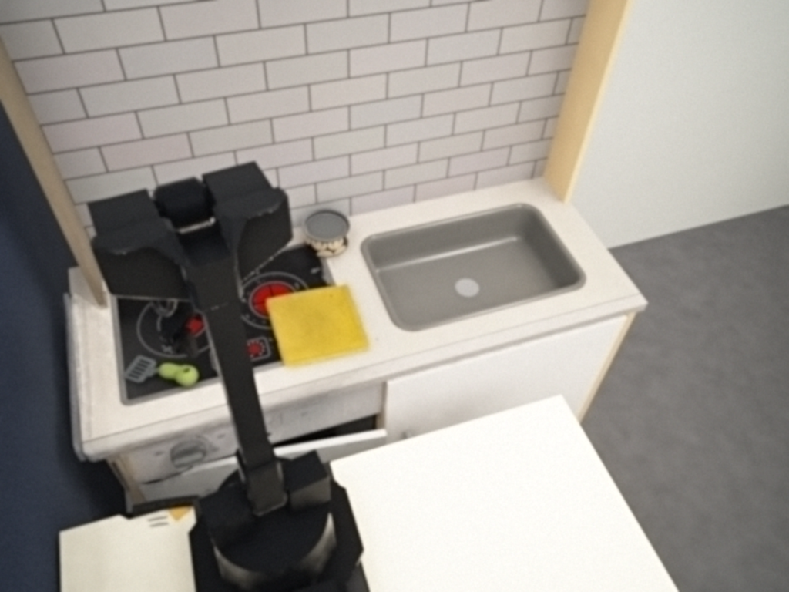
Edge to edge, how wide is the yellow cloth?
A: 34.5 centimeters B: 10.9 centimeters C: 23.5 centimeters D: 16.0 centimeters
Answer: B
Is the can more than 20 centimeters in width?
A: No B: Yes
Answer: A
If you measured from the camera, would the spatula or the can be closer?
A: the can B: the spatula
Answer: B
